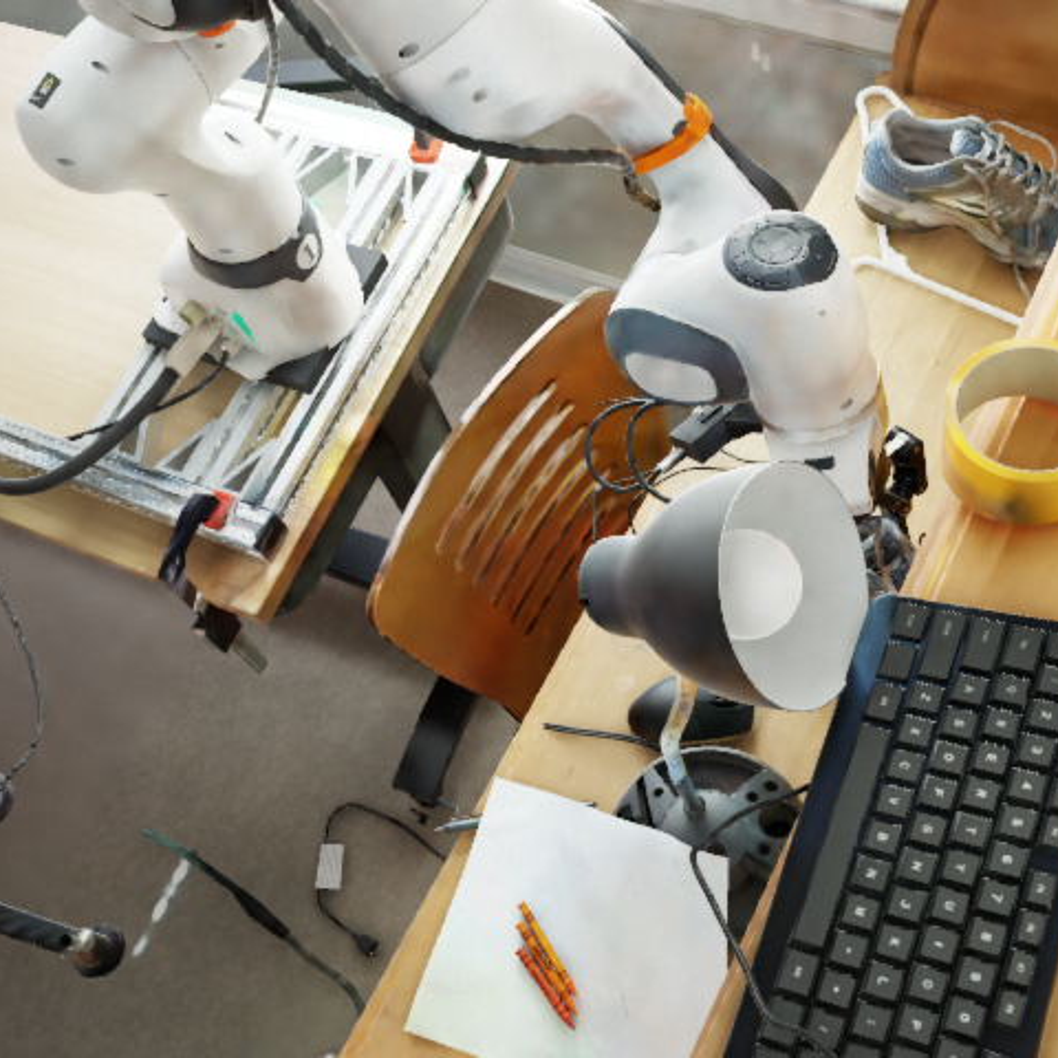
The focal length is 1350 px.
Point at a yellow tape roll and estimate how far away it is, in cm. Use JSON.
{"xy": [979, 373], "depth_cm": 74.2}
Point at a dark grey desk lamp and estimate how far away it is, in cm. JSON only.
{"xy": [752, 585], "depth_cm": 67.3}
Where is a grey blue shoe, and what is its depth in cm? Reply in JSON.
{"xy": [1026, 230], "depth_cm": 127.1}
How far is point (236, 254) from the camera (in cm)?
122.2
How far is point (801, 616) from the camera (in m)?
0.742
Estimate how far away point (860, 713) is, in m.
0.687
